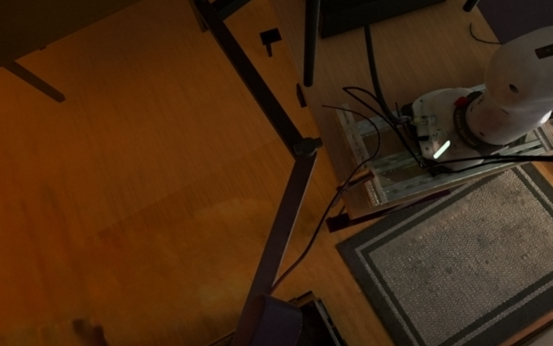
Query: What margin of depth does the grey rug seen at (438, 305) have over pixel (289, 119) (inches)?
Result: 38.3 inches
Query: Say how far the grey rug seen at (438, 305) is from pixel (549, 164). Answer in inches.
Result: 37.9 inches
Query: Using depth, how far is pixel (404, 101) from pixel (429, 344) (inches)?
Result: 45.4 inches
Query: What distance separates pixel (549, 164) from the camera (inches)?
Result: 58.8 inches
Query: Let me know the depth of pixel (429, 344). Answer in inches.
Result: 51.1 inches
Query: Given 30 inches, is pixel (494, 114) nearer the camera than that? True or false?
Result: true
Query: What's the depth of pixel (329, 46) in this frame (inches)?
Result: 36.0 inches
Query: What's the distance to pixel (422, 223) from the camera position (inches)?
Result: 57.2 inches
